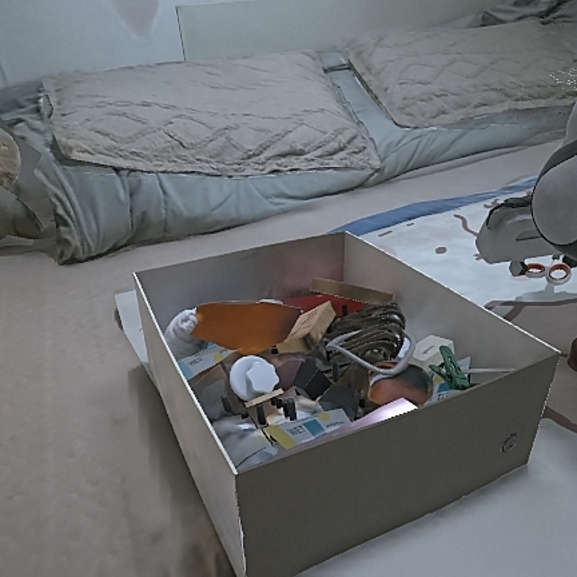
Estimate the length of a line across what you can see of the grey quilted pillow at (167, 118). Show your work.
Real size ≈ 69.3 cm
Edge pixels: (49, 125), (344, 108)
Size in pixels = √((344 − 49)² + (125 − 108)²) = 295 px
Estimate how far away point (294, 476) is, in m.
0.298
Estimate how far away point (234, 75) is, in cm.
124.7
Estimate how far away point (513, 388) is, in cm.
36.7
